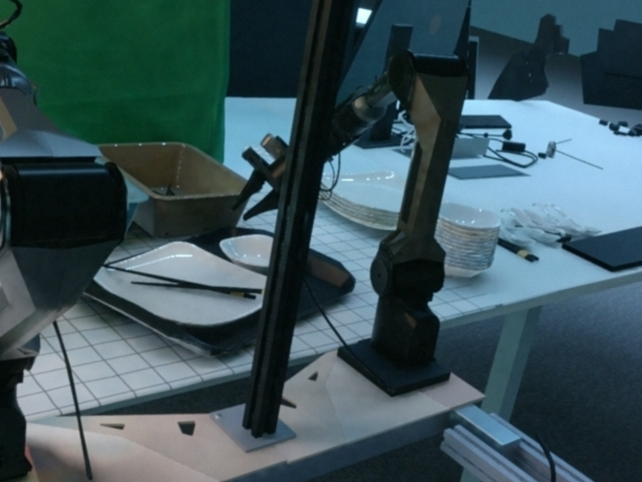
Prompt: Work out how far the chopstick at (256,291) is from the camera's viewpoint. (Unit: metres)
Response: 1.34 m

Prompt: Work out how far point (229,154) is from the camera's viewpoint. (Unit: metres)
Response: 2.11 m

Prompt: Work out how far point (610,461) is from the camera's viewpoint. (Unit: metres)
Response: 2.52 m

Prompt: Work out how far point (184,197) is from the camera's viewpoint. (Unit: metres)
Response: 1.50 m

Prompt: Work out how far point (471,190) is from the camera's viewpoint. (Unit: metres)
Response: 2.20 m

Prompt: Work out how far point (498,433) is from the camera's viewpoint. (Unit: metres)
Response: 1.15 m

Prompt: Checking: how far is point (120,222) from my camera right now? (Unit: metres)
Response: 0.68 m

